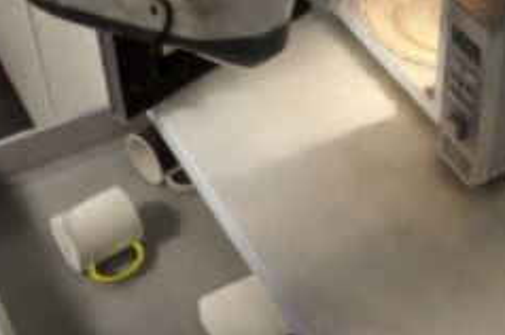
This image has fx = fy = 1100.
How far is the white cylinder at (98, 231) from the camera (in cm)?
146.7
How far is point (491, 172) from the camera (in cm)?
131.2
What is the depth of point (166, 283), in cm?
147.9
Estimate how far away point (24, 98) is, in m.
2.553
